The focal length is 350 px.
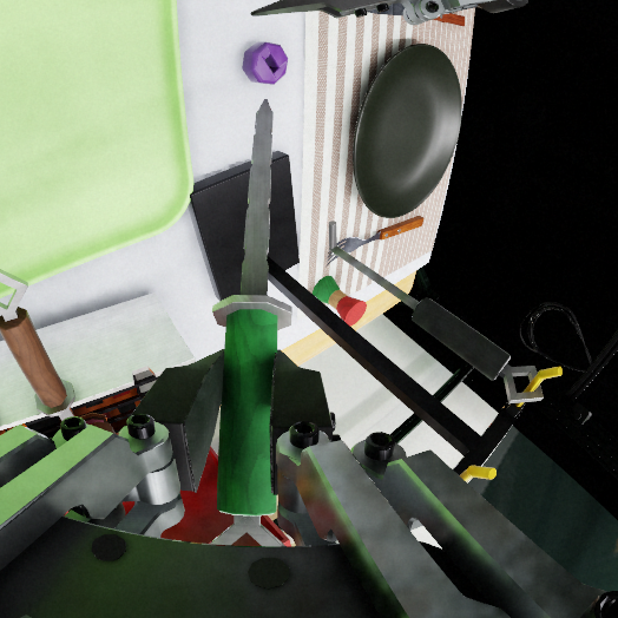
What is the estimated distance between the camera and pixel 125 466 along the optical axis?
4.8 cm

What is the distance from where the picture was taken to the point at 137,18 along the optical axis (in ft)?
0.462

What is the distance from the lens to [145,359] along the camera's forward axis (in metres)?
0.221

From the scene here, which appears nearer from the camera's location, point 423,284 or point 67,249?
point 67,249

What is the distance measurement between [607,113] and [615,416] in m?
1.113

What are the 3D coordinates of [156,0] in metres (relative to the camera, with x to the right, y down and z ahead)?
(-0.092, -0.186, 0.139)

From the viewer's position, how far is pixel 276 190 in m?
0.281

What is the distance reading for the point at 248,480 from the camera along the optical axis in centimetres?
9.4

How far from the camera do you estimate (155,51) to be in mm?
162

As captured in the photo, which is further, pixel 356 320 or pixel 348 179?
pixel 356 320

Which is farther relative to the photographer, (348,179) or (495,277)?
(495,277)

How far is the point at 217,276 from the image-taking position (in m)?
0.295

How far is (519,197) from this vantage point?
1155mm

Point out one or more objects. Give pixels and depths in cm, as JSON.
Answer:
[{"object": "hourglass-shaped block", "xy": [354, 315], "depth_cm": 40.2}, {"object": "green-handled utensil", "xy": [250, 469], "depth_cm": 9.6}, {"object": "brown-handled utensil", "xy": [24, 348], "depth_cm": 13.9}, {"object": "round dark plate", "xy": [402, 175], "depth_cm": 39.8}, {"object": "stand", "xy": [281, 199], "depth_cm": 29.0}]

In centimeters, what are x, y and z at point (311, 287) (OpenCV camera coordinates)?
(0.4, -2.6, 41.9)

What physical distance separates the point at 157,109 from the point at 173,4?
0.073m

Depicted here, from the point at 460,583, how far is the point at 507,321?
1.570 m

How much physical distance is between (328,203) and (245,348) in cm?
27.4
